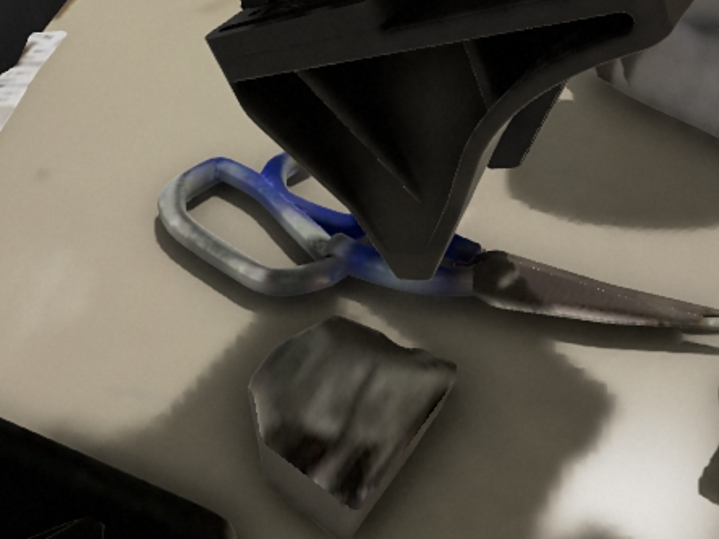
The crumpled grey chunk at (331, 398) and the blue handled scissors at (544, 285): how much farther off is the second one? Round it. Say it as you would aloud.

Four centimetres

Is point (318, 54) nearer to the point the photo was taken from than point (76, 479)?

Yes

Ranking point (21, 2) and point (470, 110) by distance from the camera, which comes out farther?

Point (21, 2)

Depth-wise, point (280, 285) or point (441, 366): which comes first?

Point (441, 366)

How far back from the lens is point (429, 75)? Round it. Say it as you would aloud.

Seventeen centimetres

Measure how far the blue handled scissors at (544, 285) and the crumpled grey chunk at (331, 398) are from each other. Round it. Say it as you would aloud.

Eight centimetres

